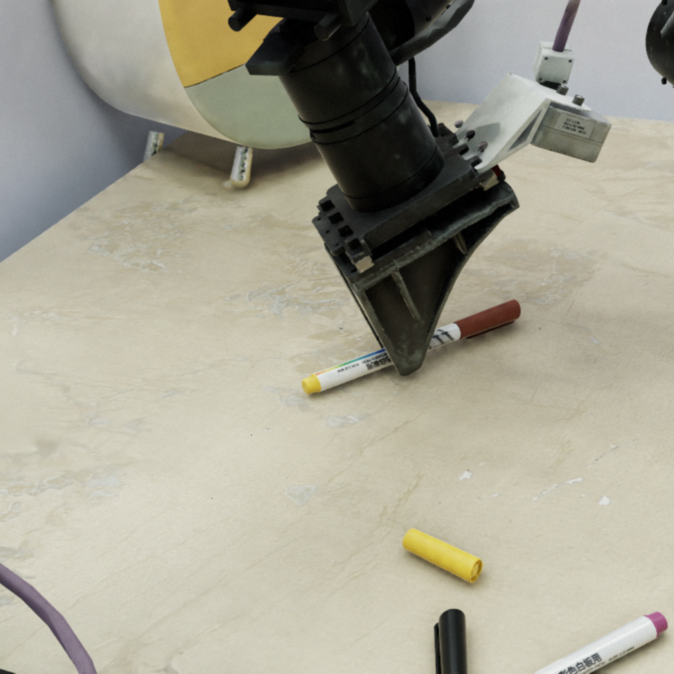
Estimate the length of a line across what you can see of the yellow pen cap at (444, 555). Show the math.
Physical size ~ 4.1 cm
Edges: (404, 535), (480, 573)
Size in pixels = sqrt((480 - 404)**2 + (573 - 535)**2) = 85 px
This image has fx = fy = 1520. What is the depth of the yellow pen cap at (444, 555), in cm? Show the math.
Distance = focal length * physical size / size in pixels = 1520 * 4.1 / 85 = 73.3 cm
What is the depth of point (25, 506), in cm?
80.9
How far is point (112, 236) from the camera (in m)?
1.091
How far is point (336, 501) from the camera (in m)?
0.775
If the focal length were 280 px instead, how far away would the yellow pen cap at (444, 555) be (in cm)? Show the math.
Distance = focal length * physical size / size in pixels = 280 * 4.1 / 85 = 13.5 cm
